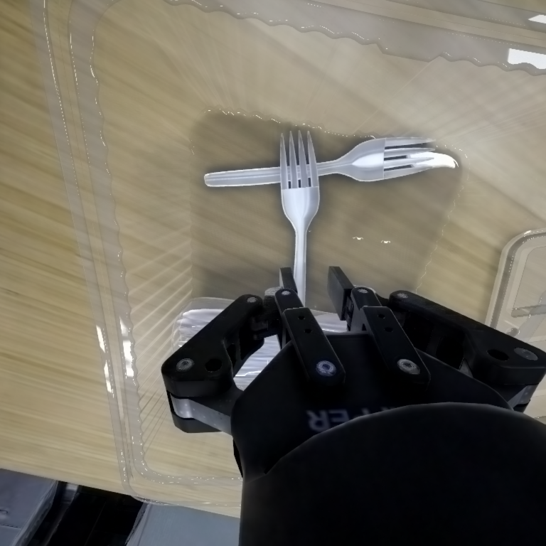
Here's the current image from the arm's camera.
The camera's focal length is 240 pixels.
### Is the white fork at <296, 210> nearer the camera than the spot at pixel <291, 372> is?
No.

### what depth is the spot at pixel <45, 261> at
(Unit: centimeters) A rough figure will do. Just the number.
19

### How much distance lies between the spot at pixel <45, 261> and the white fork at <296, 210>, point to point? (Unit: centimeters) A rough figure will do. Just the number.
20

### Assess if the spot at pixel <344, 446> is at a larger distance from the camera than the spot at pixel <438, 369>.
No.

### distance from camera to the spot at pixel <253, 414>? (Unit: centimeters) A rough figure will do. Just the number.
7

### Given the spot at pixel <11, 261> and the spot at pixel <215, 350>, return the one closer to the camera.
spot at pixel <215, 350>

